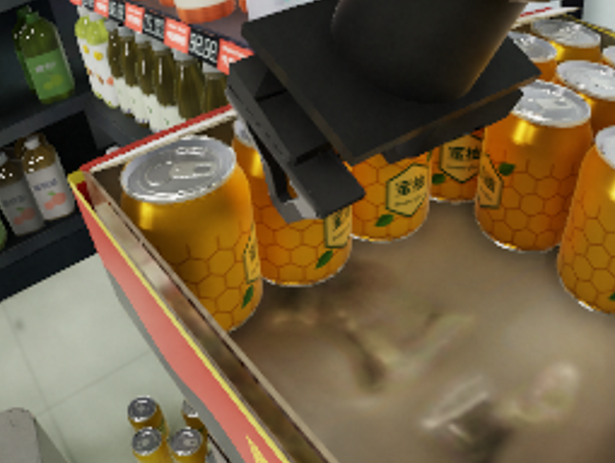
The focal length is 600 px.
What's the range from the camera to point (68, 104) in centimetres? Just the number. 130.6
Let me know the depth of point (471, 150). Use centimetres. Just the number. 37.4
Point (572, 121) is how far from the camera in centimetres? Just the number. 30.5
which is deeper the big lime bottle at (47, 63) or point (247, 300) big lime bottle at (47, 63)
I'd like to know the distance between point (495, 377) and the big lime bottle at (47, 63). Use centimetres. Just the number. 126.6
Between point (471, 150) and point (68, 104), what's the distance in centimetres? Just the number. 116.9
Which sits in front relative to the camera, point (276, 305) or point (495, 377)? point (495, 377)
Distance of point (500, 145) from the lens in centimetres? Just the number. 32.9
